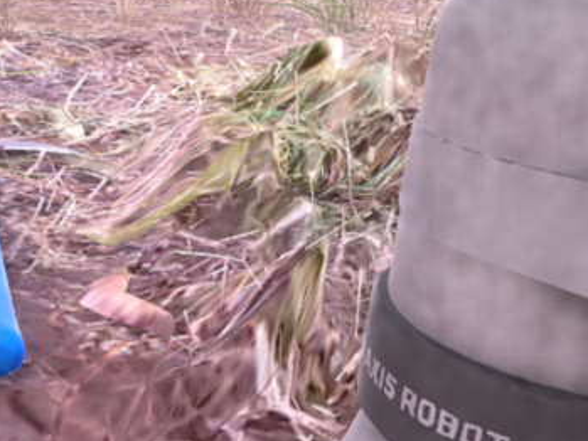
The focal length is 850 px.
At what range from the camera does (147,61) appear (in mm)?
1586

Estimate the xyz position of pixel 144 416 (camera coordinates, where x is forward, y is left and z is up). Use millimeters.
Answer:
(435, 78, -103)

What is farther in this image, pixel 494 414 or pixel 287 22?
pixel 287 22

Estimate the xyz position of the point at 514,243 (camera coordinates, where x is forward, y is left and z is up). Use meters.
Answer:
(0.212, -0.053, -0.006)

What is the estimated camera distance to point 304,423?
0.462 metres

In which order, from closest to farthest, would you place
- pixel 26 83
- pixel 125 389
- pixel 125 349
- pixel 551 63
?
pixel 551 63
pixel 125 389
pixel 125 349
pixel 26 83

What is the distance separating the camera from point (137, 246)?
65.8 cm

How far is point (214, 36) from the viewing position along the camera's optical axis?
6.152ft

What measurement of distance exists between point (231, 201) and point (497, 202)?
508mm

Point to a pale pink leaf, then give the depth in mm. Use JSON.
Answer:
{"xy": [108, 292], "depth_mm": 557}

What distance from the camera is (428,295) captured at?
0.236 meters

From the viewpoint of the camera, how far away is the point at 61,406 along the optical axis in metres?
0.432

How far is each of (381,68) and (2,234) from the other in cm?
41.6

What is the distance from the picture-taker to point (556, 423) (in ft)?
0.698

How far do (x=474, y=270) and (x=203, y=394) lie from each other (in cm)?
27.4

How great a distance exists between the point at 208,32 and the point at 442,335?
181.5cm

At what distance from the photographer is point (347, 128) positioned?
2.877 ft

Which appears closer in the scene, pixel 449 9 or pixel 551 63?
pixel 551 63
